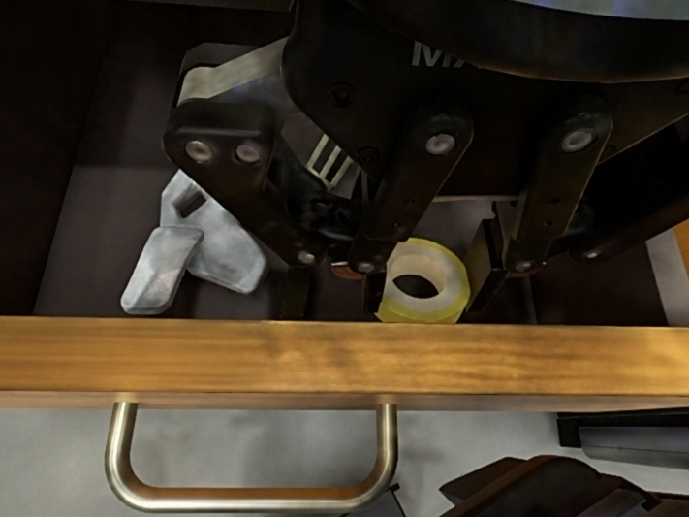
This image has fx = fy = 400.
### Measured only along the gripper's pointing direction, how far away from the fingertips is the white plastic clip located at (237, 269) (mm)? Just the number.
23

### Estimate the sideways and vertical offset of the white plastic clip from the gripper's line of sight. I need it in mm. Just the number. Use signs: + is left and down.
[87, -22]

